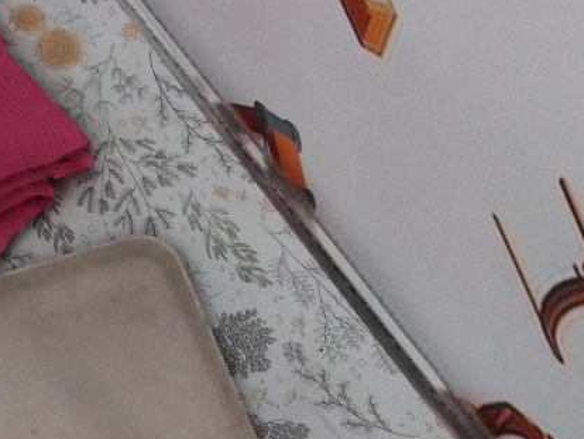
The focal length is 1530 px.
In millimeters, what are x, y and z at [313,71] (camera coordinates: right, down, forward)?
(17, -115, 1193)

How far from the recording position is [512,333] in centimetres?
113.4

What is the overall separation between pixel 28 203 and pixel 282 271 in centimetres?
21.5

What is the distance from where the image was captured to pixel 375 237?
1.246 m

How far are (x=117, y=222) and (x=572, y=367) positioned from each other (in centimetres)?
40.5

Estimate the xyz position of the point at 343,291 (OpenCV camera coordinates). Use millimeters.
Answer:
(44, 61, 1287)

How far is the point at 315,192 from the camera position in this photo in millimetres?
1299

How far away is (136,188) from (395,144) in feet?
0.841

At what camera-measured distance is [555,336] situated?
1085 mm

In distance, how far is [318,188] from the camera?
1.291 m

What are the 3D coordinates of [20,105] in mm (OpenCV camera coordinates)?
(-224, -94, 1277)

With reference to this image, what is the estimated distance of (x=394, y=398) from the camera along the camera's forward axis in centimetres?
123.6

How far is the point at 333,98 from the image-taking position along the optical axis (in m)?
1.188

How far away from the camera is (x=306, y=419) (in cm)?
121.6

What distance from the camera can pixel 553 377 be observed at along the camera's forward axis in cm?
111.5
